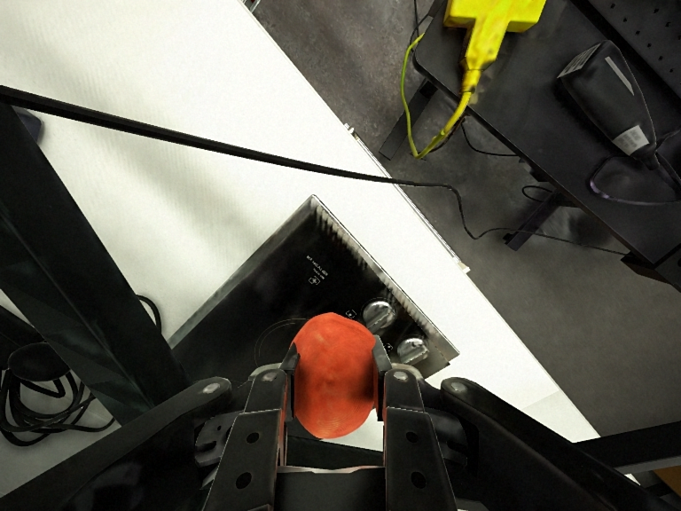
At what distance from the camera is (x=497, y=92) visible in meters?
0.310

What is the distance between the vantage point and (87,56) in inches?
7.74

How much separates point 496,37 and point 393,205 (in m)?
0.259

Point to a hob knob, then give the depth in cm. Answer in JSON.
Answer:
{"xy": [374, 311], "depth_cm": 27.0}

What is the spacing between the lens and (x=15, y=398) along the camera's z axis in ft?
0.921

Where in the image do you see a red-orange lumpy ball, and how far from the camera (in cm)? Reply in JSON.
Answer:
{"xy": [330, 389], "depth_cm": 8.7}

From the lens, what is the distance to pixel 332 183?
0.229 meters

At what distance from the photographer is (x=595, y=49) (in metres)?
0.261

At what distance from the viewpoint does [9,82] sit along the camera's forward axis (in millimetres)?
205

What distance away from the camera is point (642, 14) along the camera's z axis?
0.881ft

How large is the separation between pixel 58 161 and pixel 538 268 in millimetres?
1740

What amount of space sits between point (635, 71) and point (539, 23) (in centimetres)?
16.1

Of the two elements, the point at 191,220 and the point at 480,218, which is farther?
the point at 480,218

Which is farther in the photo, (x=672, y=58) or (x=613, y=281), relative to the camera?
(x=613, y=281)

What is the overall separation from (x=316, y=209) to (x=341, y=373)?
18.0cm

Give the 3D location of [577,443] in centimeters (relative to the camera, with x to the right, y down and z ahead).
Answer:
(26.8, 21.2, 23.6)

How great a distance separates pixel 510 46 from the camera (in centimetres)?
29.2

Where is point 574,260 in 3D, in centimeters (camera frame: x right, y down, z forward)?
(131.1, 2.7, 116.9)

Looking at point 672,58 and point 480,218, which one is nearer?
point 672,58
